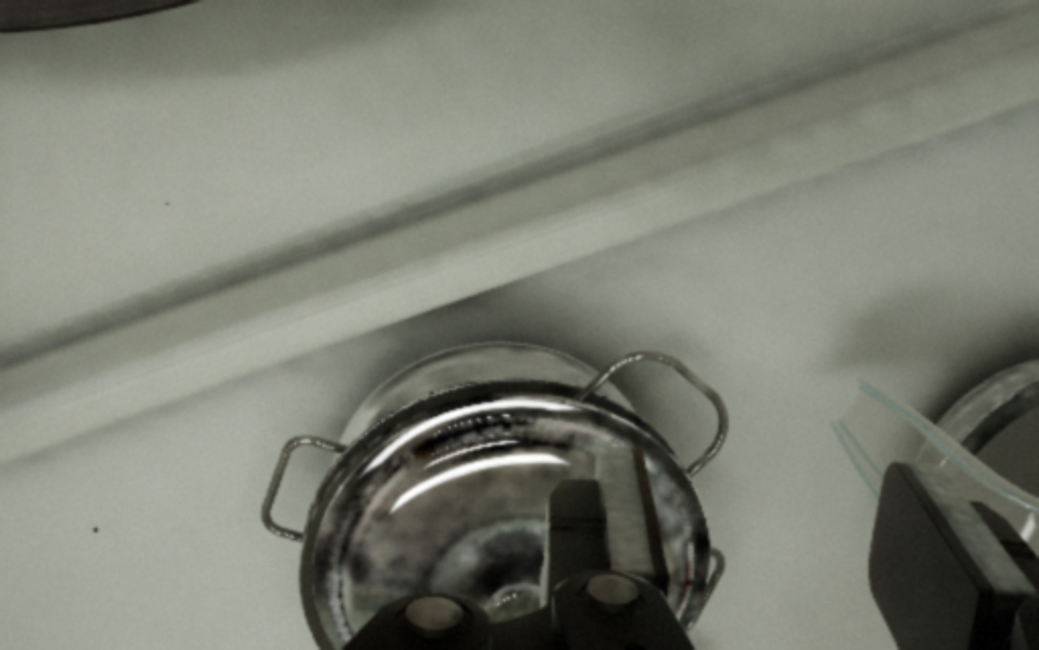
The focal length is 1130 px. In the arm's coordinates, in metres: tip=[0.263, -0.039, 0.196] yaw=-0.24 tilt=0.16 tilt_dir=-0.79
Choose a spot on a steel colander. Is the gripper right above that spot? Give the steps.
Steel colander: at (678, 368)
Where the gripper would land: (595, 220)
Error right in the picture: about 0.015 m
Error up in the picture: about -0.023 m
Picture right, in the arm's axes = (cos(yaw), sin(yaw)) = (cos(-0.24), sin(-0.24)) = (0.971, -0.238)
Picture up, in the arm's axes = (-sin(yaw), cos(yaw)) = (0.238, 0.971)
Move = error right * picture right + error up * picture up = 0.015 * (0.971, -0.238) + (-0.023) * (0.238, 0.971) = (0.009, -0.026) m
Goal = tip + move = (0.263, -0.039) + (0.009, -0.026) = (0.272, -0.065) m
Length of the move = sqrt(0.009^2 + (-0.026)^2) = 0.028 m
Lined up (within 0.02 m)? 0.028 >= 0.02, so no
